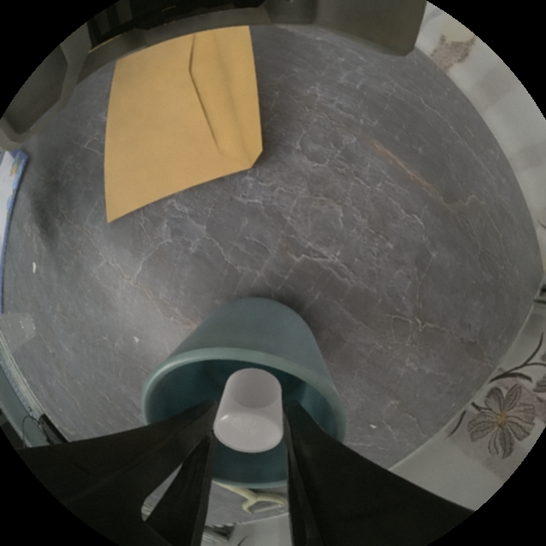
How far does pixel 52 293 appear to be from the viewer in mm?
130

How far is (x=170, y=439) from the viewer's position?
35 mm

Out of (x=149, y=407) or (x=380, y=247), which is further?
(x=380, y=247)

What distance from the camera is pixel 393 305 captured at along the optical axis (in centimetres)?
12.7

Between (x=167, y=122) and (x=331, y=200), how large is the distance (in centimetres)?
12.7

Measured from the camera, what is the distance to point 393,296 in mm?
127

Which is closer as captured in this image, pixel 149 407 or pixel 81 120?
pixel 149 407

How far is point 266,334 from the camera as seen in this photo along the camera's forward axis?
0.068 meters

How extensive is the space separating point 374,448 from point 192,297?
0.210 meters

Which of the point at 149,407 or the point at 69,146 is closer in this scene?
the point at 149,407

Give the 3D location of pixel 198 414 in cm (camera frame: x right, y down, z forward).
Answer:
(-2.4, 4.5, 5.6)

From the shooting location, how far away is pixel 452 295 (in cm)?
12.6

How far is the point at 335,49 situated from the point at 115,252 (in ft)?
0.807

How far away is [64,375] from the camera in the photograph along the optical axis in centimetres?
13.8

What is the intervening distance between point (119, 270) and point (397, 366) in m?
0.214

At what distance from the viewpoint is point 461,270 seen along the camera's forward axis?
12.4cm

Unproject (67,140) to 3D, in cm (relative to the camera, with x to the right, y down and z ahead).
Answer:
(-20.7, -13.4, 11.6)
